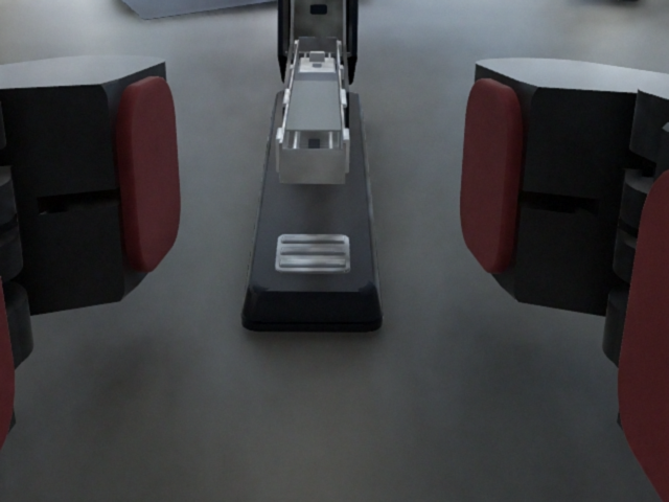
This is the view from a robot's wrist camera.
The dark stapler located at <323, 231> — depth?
approx. 7.3 inches
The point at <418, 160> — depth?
approx. 9.5 inches
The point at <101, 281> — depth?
approx. 5.2 inches
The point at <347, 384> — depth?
approx. 6.1 inches
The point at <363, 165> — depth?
approx. 8.5 inches
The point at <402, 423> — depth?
approx. 5.8 inches
